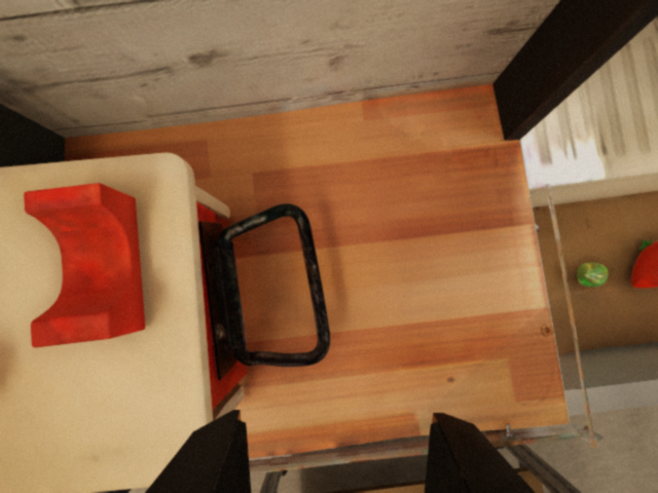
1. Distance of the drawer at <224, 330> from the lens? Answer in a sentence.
The camera is 226mm from the drawer at <224, 330>.
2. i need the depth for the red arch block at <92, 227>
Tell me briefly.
Looks like 162mm.
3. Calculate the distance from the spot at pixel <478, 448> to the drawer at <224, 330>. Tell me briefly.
About 174mm.
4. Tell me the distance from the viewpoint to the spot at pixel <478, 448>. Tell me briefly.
Depth: 77mm.
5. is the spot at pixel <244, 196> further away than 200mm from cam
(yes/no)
Yes
